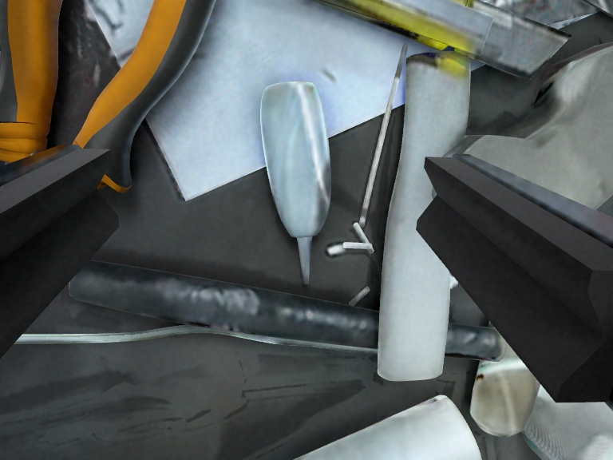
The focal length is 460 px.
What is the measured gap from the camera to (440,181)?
109mm

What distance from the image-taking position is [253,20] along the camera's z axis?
0.627 ft

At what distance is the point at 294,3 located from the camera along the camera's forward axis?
0.632 ft

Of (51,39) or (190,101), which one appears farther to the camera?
(190,101)

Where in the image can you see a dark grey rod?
[277, 315]

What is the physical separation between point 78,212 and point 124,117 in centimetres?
7.7

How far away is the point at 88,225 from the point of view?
10.4 cm

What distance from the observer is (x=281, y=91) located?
186 millimetres

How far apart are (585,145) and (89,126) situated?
0.202m

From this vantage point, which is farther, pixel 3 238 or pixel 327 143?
pixel 327 143

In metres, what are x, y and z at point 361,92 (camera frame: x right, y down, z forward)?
(0.025, -0.062, 0.208)

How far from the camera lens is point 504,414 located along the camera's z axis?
235mm

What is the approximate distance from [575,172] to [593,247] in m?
0.163

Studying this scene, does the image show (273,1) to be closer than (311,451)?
Yes

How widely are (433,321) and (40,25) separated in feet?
0.629

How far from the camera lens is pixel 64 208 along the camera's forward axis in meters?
0.095

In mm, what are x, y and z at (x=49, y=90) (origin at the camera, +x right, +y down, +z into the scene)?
(-94, -51, 170)

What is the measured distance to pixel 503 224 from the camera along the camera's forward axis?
3.08 inches
